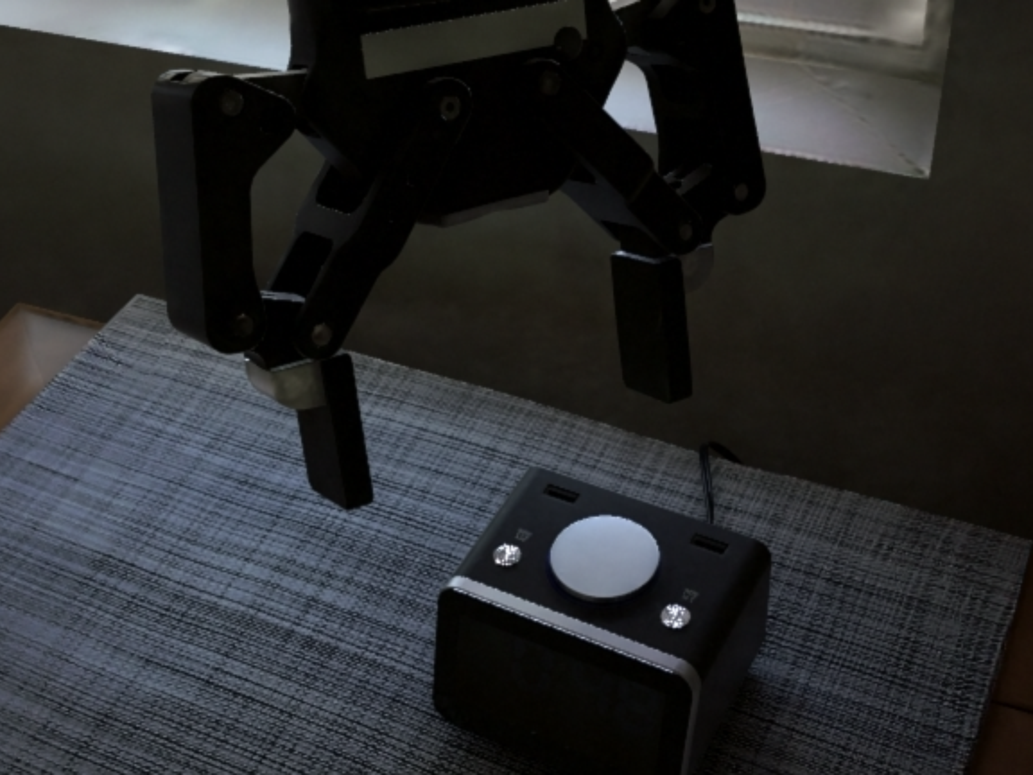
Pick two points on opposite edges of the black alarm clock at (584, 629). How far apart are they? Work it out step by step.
Physical size ≈ 11.2 cm
Endpoints: (445, 583), (742, 682)
Size in pixels = sqrt((742 - 445)^2 + (682 - 583)^2) = 313 px
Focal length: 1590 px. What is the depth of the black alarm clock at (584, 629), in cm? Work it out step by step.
Distance = focal length * physical size / size in pixels = 1590 * 11.2 / 313 = 56.9 cm
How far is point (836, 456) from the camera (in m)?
0.76
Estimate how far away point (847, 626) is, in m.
0.61
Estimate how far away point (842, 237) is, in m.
0.68
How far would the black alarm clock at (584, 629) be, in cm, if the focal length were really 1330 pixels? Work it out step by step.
Distance = focal length * physical size / size in pixels = 1330 * 11.2 / 313 = 47.6 cm
